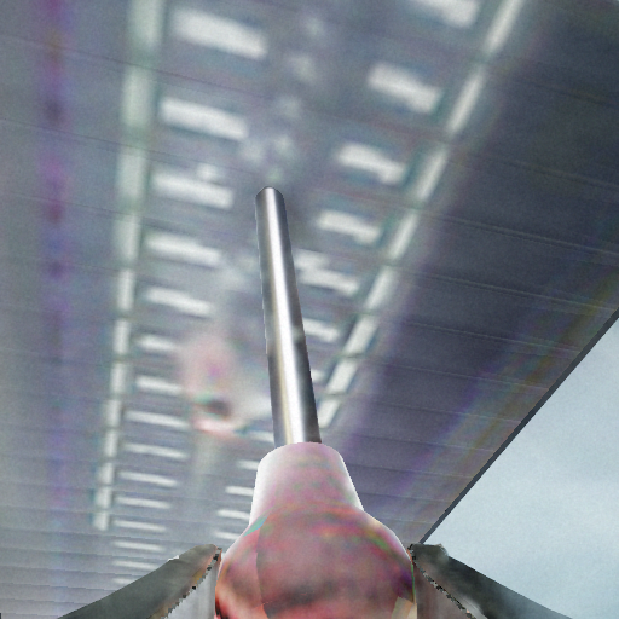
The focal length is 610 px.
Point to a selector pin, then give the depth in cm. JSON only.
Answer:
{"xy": [301, 570], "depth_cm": 7.2}

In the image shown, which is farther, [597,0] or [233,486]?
[233,486]

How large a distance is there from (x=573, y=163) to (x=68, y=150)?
0.135 metres

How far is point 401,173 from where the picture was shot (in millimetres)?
166

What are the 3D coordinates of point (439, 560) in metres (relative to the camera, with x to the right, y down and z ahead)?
(0.017, 0.032, 0.078)

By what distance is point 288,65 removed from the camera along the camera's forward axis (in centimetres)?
14.5

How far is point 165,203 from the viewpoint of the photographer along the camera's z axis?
0.557 feet

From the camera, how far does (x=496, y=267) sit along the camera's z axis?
0.626ft

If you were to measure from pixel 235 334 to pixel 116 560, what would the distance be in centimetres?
18.2

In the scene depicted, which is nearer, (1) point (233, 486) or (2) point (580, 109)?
(2) point (580, 109)

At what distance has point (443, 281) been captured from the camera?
0.637 feet

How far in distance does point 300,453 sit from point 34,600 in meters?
0.331

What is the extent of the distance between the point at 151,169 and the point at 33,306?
66mm

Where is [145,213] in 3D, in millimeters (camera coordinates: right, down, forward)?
(-46, -27, 172)

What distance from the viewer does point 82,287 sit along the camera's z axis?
7.45 inches

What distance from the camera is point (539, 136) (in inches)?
6.31

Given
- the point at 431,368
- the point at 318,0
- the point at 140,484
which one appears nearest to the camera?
the point at 318,0

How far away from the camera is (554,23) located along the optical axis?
0.141m
